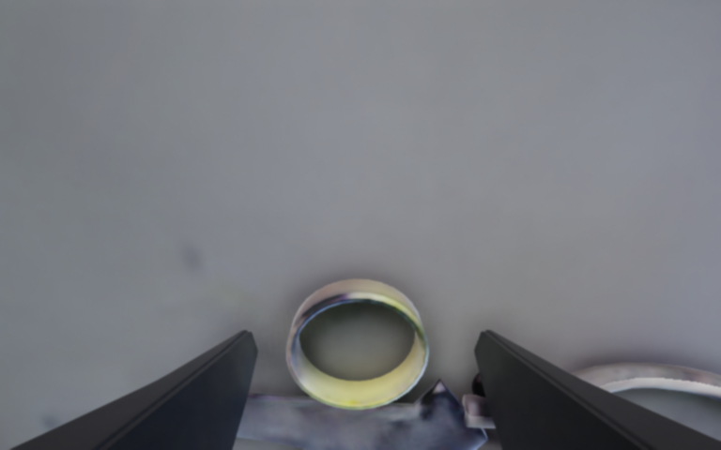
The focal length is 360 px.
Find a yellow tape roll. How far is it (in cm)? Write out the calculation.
Location: (357, 399)
Opposite edges: (287, 344), (427, 344)
Size in pixels = 427 - 287 = 140 px
True size ≈ 4.1 cm
Distance from the camera = focal length · true size / size in pixels = 360 · 4.1 / 140 = 10.5 cm
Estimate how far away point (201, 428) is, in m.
0.076
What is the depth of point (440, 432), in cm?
12.7
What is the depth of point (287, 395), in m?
0.125
